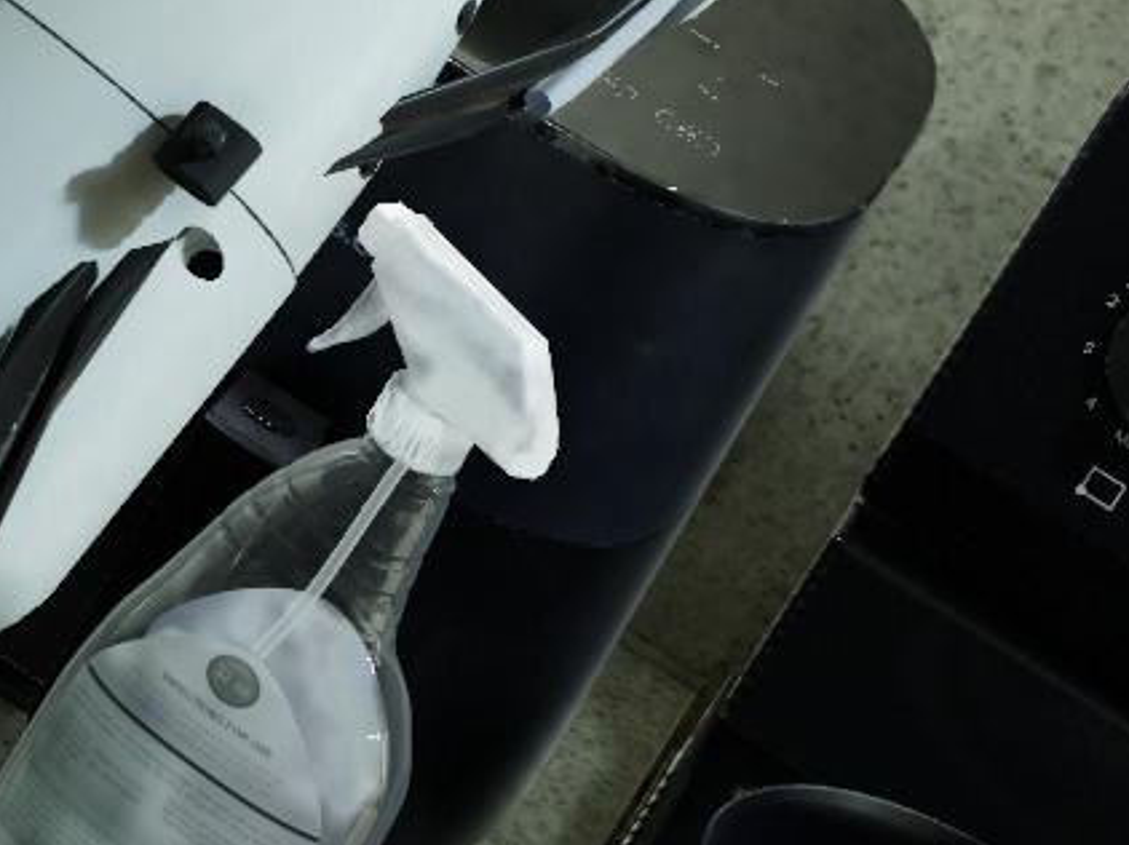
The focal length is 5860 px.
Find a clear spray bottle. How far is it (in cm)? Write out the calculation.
Position in the image: (282, 667)
Endpoints: (93, 630), (390, 828)
Size in pixels = sqrt((390 - 93)^2 + (828 - 630)^2) = 357 px
Real size: about 11.2 cm
Distance from the camera = focal length * real size / size in pixels = 5860 * 11.2 / 357 = 183.8 cm
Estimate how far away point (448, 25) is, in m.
0.982
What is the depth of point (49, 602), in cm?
197.4
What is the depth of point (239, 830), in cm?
182.2
